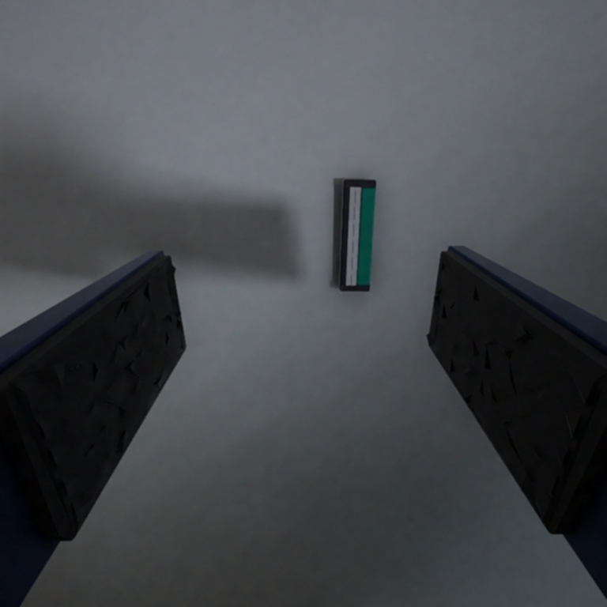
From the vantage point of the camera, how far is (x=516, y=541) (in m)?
0.164

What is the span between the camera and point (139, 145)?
117 millimetres

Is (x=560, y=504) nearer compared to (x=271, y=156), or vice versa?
(x=560, y=504)

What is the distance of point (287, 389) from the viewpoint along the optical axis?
142 mm

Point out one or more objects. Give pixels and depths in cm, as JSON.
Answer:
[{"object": "green cartridge", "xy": [359, 236], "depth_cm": 12.1}]

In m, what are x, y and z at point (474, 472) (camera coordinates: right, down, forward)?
(0.075, 0.074, 0.154)

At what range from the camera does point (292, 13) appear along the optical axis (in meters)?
0.107

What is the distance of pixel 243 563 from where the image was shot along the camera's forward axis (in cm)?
16.7

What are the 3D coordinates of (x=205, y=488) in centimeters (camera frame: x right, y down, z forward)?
(-4.3, 8.1, 15.5)

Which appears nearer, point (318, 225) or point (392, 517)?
point (318, 225)

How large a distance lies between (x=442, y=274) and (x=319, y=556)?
0.154m

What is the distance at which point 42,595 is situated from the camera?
6.76 inches

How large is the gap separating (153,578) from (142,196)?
176mm

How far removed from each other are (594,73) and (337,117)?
8.3cm

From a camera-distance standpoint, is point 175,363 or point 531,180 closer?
point 175,363

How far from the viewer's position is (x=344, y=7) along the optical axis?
107 millimetres

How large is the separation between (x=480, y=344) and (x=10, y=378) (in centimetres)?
6.8

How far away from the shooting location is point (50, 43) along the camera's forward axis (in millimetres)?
109
